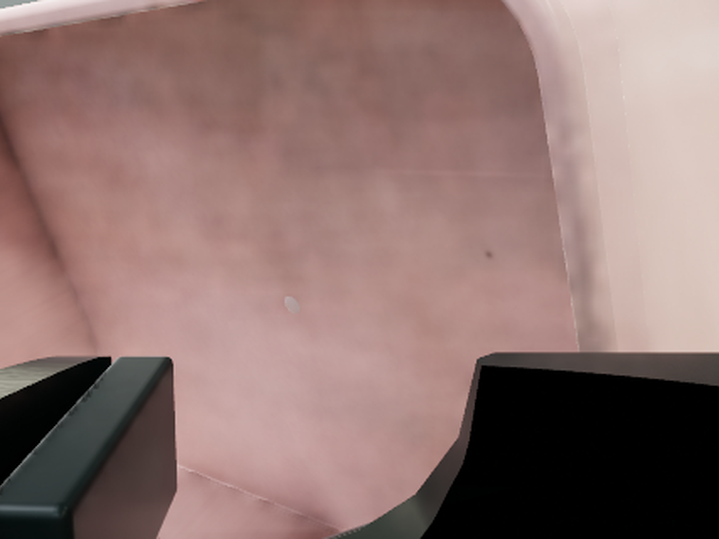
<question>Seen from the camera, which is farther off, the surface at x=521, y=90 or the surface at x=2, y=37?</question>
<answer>the surface at x=2, y=37</answer>
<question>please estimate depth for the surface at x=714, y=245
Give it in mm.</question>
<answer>130 mm</answer>
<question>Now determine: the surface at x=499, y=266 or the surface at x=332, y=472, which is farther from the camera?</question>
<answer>the surface at x=332, y=472</answer>
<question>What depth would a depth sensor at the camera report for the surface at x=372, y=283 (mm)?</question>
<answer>251 mm</answer>
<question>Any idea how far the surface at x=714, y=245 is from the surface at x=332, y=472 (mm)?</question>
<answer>211 mm</answer>
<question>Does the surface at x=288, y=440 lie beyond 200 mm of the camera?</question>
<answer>yes</answer>
